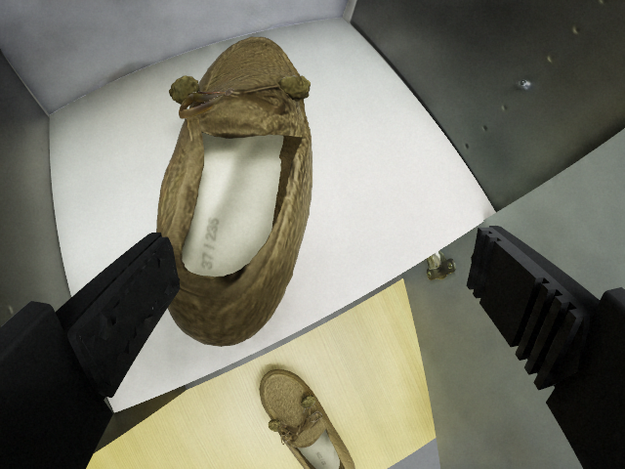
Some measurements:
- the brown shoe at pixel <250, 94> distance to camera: 17 cm
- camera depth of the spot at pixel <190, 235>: 18 cm
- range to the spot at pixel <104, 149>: 23 cm
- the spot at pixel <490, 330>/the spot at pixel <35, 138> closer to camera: The spot at pixel <35, 138>
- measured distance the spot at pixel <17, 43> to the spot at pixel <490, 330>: 51 cm
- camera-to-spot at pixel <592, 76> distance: 13 cm
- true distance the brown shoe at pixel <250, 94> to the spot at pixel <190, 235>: 9 cm
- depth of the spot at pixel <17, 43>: 14 cm
